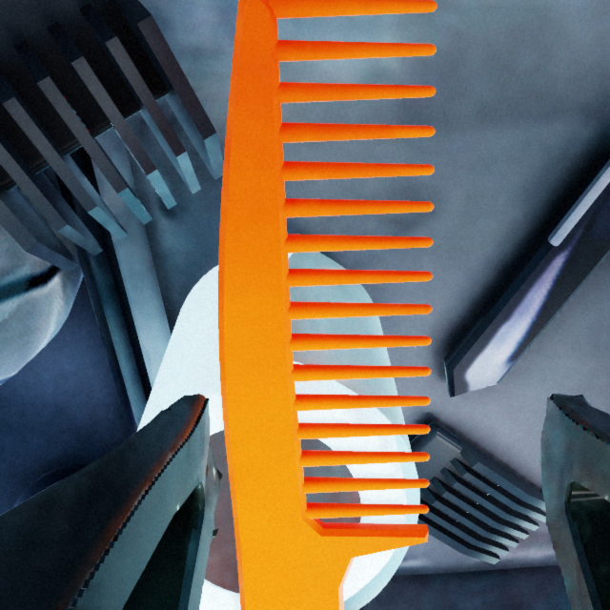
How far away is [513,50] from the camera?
0.198 m

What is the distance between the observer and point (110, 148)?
0.199m

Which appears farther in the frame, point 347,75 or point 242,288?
point 347,75

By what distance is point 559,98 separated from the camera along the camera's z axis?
20.4 centimetres

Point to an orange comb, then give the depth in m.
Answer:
(256, 321), 0.137 m

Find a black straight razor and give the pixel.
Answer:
(516, 303)

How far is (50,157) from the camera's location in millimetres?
139

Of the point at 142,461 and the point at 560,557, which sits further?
the point at 560,557

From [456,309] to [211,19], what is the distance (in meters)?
0.114

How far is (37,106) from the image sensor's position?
0.477ft

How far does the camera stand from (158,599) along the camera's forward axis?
0.094 m

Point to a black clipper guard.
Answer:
(56, 75)

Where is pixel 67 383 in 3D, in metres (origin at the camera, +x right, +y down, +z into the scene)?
(-0.082, 0.027, 0.249)

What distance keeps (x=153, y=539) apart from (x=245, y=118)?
0.074 metres

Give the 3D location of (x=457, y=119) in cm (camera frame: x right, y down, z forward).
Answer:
(4.3, -5.3, 20.6)

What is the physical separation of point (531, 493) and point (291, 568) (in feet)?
0.413

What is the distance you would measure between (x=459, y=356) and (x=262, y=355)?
0.350ft

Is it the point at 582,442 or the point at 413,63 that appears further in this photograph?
the point at 413,63

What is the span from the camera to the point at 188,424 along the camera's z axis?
9.6 cm

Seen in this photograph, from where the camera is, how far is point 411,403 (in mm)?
146
